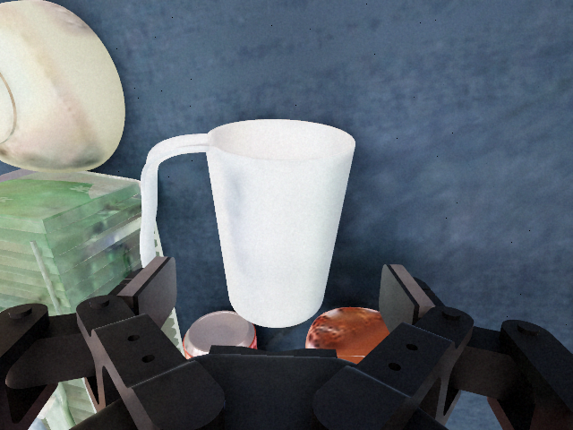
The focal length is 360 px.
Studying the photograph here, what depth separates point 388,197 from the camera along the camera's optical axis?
229mm

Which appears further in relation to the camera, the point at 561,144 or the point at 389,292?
the point at 561,144

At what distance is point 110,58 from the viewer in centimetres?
24.2

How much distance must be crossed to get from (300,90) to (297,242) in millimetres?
98

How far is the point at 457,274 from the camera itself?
23.6 cm

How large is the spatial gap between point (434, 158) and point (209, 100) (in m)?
0.148

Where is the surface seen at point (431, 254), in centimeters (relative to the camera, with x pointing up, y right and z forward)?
(-2.6, 9.6, 23.6)

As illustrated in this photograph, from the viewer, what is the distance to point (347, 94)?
0.212 metres

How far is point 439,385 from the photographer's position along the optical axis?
82 mm

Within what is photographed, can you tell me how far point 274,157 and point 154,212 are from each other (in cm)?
8.5

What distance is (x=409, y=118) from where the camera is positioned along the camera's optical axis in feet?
0.683

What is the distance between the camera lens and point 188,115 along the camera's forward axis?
0.800ft

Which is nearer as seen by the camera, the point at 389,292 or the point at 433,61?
the point at 389,292

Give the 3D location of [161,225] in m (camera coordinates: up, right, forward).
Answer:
(-0.008, -0.100, 0.286)

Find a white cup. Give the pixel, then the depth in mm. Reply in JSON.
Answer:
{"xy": [295, 193], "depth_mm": 165}

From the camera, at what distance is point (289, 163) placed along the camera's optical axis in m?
0.157

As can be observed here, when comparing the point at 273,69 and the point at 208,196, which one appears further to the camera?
the point at 208,196

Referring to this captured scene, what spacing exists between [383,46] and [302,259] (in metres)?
0.126

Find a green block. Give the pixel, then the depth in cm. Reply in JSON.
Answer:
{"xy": [41, 197], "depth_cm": 22.7}
